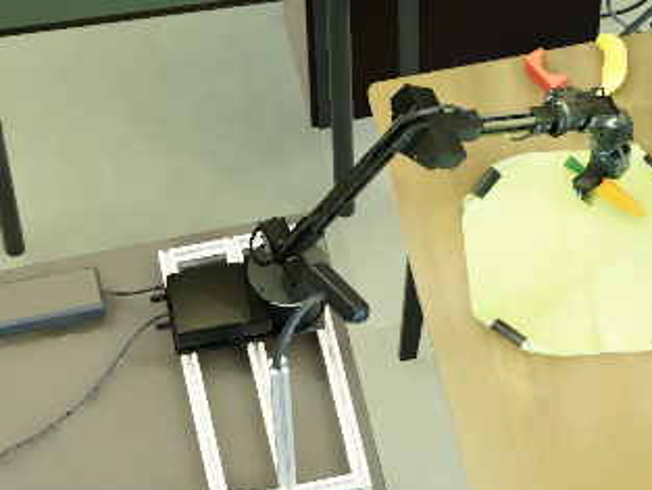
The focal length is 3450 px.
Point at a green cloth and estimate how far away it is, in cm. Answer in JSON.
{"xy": [603, 257], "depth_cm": 438.3}
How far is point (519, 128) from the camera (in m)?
4.195
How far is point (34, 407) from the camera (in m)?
4.276
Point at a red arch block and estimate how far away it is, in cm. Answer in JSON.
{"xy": [540, 59], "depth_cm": 448.8}
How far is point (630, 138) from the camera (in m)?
4.309
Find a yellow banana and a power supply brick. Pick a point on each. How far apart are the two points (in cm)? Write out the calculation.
Yellow banana: pixel (613, 63), depth: about 449.0 cm
Power supply brick: pixel (88, 303), depth: about 430.7 cm
Offset in the image plane: about 73.2 cm
Depth offset = 449.0 - 430.7 = 18.3 cm
Total distance = sqrt(offset in the image plane^2 + depth offset^2) = sqrt(73.2^2 + 18.3^2) = 75.5 cm
